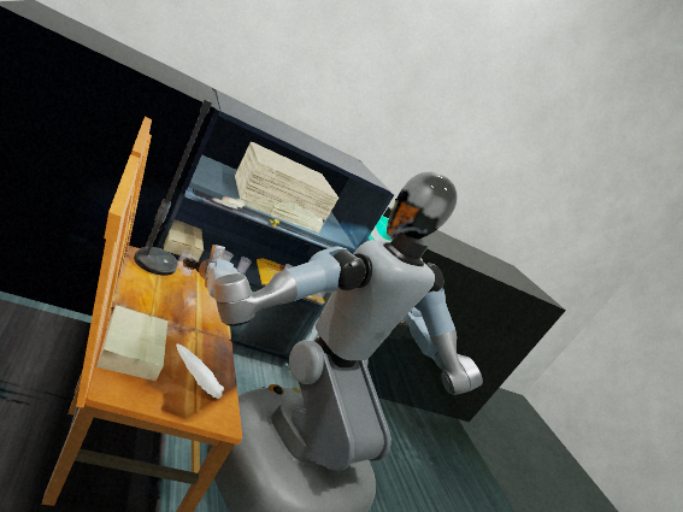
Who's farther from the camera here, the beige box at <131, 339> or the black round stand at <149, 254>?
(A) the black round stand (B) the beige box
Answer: A
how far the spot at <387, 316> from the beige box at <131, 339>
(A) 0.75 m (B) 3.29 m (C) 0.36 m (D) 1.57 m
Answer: A
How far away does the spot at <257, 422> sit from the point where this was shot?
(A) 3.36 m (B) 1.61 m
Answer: B
